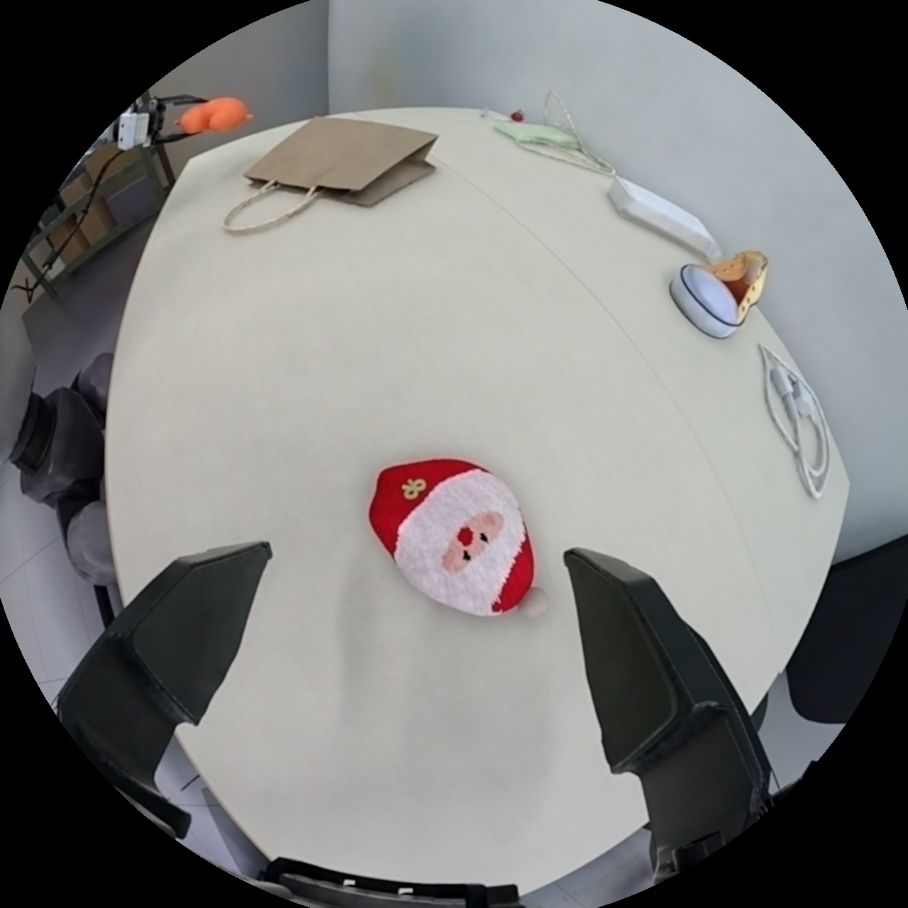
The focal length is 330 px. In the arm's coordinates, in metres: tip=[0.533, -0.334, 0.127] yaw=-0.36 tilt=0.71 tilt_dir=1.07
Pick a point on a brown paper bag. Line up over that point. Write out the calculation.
Brown paper bag: at (375, 157)
Going straight down, the gripper lands at: (405, 565)
Gap right in the picture: about -0.069 m
Gap up in the picture: about 0.378 m
Picture right, in the arm's axes = (cos(yaw), sin(yaw)) = (cos(-0.36), sin(-0.36)) = (0.936, -0.352)
Picture up, in the arm's axes = (-sin(yaw), cos(yaw)) = (0.352, 0.936)
Move = gap right * picture right + gap up * picture up = -0.069 * (0.936, -0.352) + 0.378 * (0.352, 0.936) = (0.068, 0.378) m
New position = tip + move = (0.533, -0.334) + (0.068, 0.378) = (0.601, 0.044) m
Length of the move = sqrt(0.068^2 + 0.378^2) = 0.384 m
Already lined up (within 0.02 m)? 0.384 >= 0.02, so no
